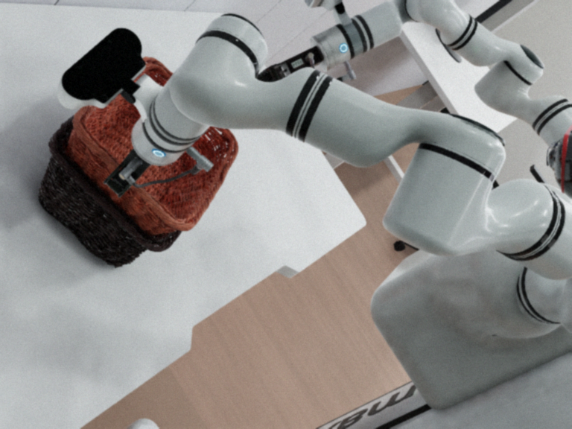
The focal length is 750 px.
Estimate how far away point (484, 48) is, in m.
1.211
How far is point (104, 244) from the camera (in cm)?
98.2
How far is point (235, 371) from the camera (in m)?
2.316
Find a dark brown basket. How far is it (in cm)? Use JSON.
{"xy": [56, 188], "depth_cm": 94.9}
